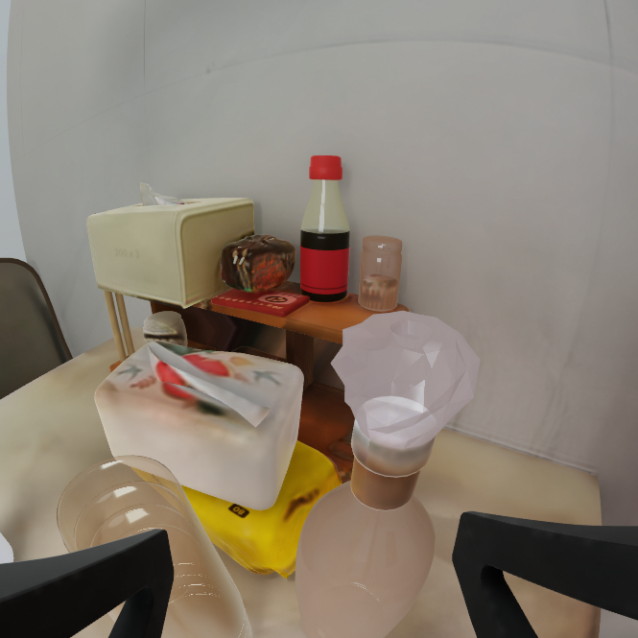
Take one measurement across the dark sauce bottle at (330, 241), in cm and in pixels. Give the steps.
Actual size ~ 5.0 cm
Edges: (300, 241), (349, 241)
Size in the image = 349 - 300 = 49 px
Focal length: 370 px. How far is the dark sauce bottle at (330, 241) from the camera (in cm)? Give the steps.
Depth = focal length * actual size / size in the image = 370 * 5.0 / 49 = 37.8 cm
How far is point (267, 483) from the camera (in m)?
0.235
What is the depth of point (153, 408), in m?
0.233
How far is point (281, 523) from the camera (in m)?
0.249
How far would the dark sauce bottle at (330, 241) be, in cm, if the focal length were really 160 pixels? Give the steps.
Depth = focal length * actual size / size in the image = 160 * 5.0 / 49 = 16.3 cm
